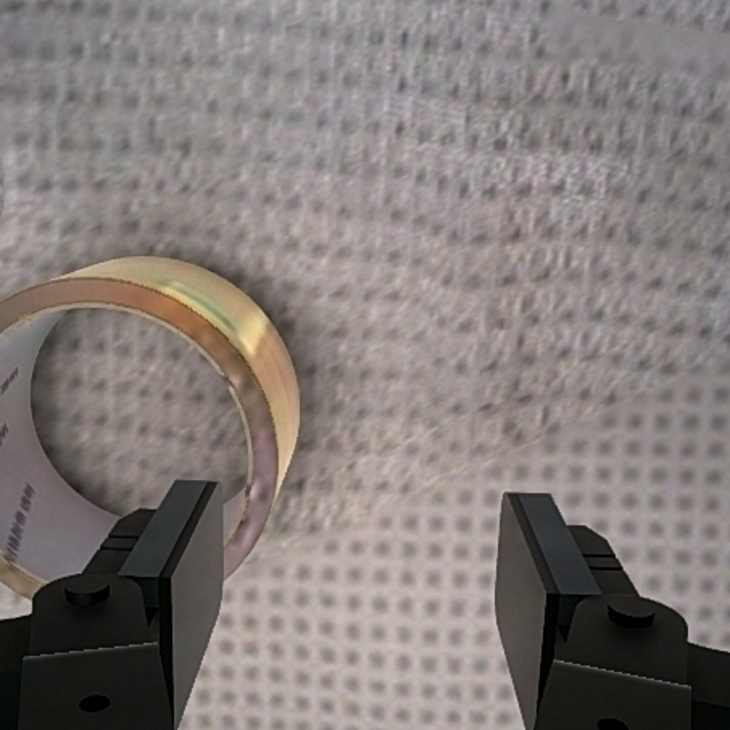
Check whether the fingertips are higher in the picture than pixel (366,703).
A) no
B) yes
B
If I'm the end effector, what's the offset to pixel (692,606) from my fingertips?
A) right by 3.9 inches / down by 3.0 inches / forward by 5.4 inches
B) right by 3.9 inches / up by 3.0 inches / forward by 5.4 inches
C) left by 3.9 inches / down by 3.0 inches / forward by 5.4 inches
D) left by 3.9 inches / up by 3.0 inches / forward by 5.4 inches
A
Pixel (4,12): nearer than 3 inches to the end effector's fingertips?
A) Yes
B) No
B
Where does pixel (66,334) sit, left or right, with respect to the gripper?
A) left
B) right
A
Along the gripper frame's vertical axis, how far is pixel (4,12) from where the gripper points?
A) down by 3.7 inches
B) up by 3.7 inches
B
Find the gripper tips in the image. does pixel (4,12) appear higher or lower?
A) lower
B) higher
B
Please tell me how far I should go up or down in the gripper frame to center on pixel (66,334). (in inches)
Up by 0.2 inches.
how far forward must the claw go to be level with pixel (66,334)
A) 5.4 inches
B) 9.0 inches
A
